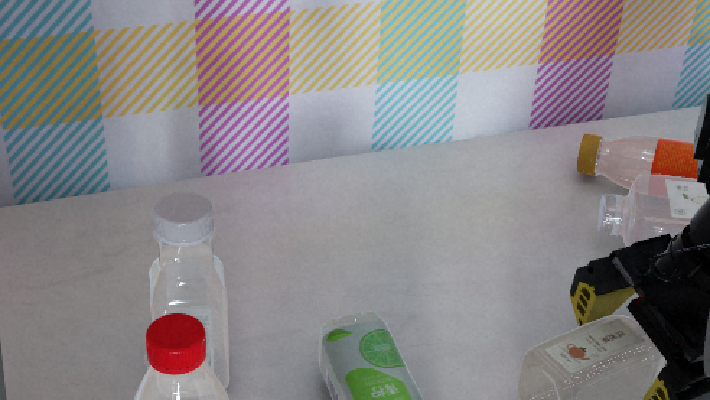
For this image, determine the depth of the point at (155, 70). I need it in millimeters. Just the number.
1023

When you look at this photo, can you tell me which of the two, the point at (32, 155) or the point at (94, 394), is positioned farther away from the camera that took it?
point at (32, 155)

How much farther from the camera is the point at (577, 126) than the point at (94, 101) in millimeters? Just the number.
184

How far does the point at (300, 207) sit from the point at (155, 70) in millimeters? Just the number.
183

